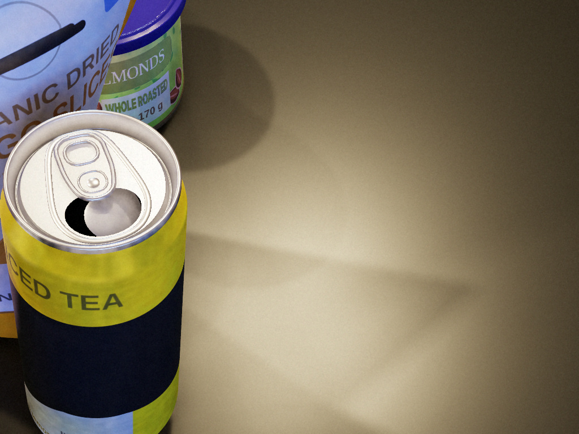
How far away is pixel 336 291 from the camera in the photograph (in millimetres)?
547

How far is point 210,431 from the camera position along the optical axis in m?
0.504

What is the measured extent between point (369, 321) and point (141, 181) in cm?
17.3

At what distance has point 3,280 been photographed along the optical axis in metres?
0.483

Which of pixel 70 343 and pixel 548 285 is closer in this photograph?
pixel 70 343

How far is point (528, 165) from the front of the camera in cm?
59.7

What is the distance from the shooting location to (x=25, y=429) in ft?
1.630

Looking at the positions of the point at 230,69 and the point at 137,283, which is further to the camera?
the point at 230,69

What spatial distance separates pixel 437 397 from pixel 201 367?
96mm

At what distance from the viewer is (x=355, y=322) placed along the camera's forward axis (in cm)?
53.9

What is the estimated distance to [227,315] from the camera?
1.756 feet

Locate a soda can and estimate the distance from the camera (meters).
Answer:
(63,198), 0.389 meters

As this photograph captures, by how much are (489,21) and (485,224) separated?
0.126 meters

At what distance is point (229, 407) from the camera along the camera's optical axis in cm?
51.1

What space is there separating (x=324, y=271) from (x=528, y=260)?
0.295 feet

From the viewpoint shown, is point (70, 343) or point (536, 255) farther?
point (536, 255)

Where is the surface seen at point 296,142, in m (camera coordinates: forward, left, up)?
(0.593, -0.003, 0.034)

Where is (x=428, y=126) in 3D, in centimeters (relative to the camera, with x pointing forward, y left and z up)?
(60.6, -6.5, 4.2)
